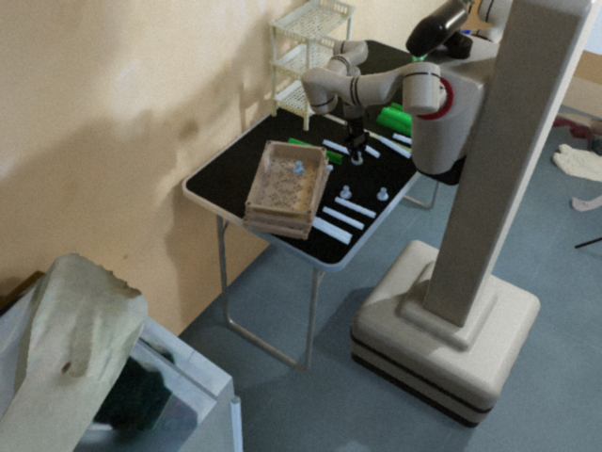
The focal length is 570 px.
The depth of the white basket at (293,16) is 1.9 meters.
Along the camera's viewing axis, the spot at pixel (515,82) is 1.3 meters out.
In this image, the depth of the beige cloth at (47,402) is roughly 1.1 meters.
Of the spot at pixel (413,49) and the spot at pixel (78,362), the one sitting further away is the spot at pixel (413,49).
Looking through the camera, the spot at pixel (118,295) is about 1.3 meters away.
